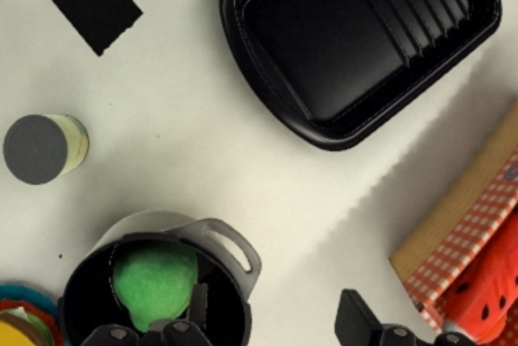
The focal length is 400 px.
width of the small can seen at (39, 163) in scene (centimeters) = 4.2
